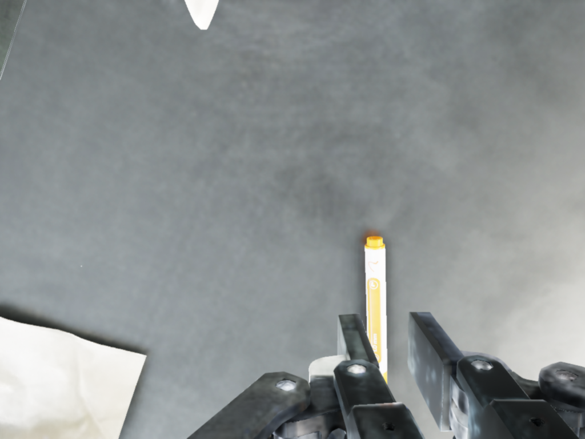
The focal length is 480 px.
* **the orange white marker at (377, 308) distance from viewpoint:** 249 millimetres
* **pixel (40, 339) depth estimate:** 259 millimetres
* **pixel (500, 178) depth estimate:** 246 millimetres
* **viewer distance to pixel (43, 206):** 249 millimetres
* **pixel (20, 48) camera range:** 232 millimetres
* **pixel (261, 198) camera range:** 248 millimetres
